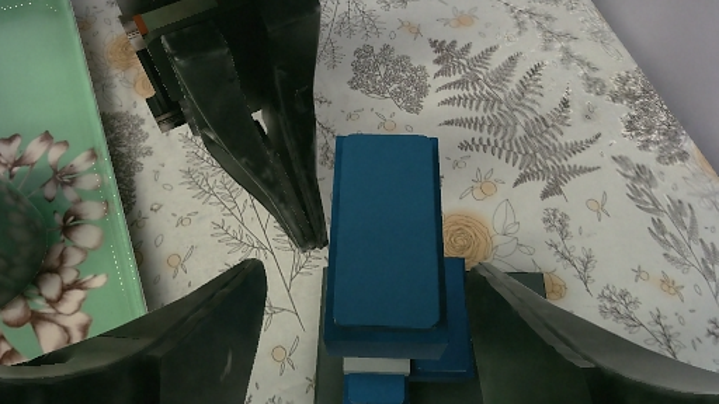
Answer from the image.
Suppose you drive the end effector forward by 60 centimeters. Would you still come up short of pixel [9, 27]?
No.
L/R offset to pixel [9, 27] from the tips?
Left by 28.2 centimeters.
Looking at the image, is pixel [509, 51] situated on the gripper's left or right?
Right.
